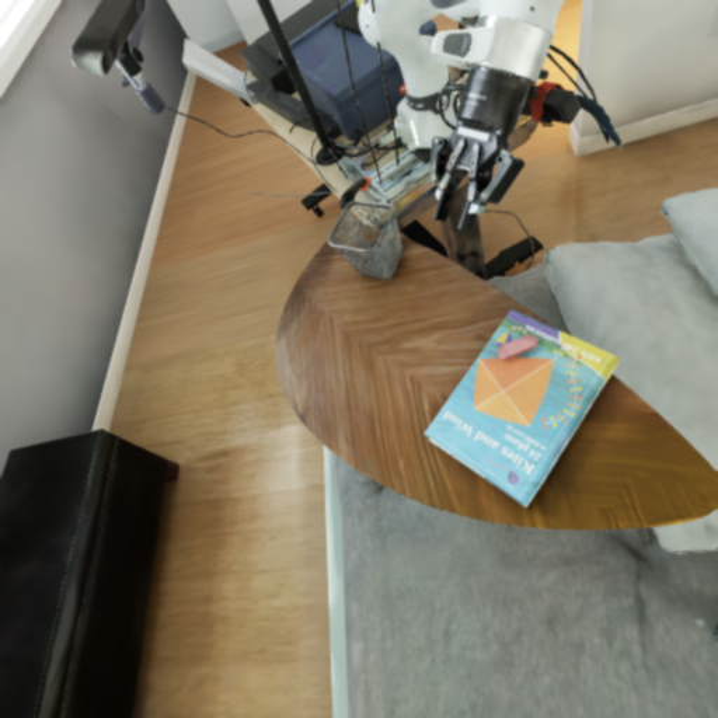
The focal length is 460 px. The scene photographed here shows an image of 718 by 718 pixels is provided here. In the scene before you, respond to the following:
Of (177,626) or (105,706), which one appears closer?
(105,706)

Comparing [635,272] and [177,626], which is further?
[177,626]

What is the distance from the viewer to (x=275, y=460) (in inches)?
74.06

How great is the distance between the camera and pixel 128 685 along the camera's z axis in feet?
4.990

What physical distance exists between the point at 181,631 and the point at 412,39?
6.416 ft

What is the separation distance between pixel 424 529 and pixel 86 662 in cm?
114.6

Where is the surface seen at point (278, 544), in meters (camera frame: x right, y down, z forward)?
(-0.297, 0.684, 1.706)

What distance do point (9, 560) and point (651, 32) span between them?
9.536 ft

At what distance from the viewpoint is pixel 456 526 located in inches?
41.81

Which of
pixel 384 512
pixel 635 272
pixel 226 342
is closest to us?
pixel 635 272

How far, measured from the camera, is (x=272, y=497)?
1.806 m

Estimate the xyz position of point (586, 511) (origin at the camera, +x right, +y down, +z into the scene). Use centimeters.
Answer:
(28.6, 19.1, 58.2)

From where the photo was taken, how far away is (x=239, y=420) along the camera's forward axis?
203.7 cm

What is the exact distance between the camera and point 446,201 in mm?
638

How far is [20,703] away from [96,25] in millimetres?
1623

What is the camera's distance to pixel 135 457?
178.0cm

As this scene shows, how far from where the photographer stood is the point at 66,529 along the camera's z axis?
148.9 centimetres
